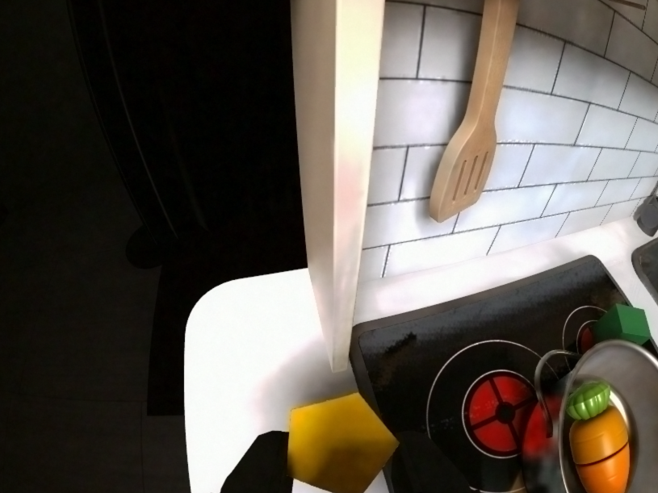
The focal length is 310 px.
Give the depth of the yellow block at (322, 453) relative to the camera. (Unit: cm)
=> 8.7 cm from the camera.
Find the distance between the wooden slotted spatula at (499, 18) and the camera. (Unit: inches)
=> It's 3.1 in away.
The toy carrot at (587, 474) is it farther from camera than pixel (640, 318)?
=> no
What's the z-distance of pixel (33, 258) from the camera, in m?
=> 0.966 m.
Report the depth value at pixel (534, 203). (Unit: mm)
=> Roughly 212 mm.
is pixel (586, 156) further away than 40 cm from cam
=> no
